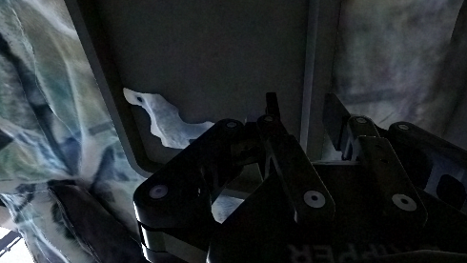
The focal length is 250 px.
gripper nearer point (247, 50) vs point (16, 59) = Point (247, 50)
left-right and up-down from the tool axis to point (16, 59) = Left 35.4cm, down 1.4cm
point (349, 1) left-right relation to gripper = Right
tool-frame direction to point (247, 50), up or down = Up
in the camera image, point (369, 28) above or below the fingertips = Above
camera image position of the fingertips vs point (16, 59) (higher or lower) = Lower
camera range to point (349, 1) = 19.6cm
